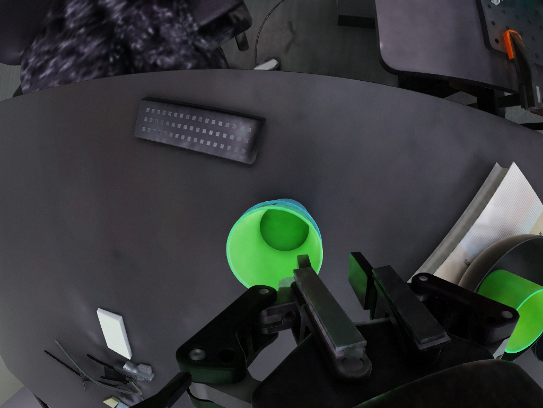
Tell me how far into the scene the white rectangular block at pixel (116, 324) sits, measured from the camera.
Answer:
15.0 inches.
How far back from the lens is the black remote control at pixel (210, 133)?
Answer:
11.5 inches.
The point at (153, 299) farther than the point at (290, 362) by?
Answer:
11.6 inches.
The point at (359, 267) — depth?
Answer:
5.7 inches.
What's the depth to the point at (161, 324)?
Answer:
14.8 inches.
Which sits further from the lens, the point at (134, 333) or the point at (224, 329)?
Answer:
The point at (134, 333).
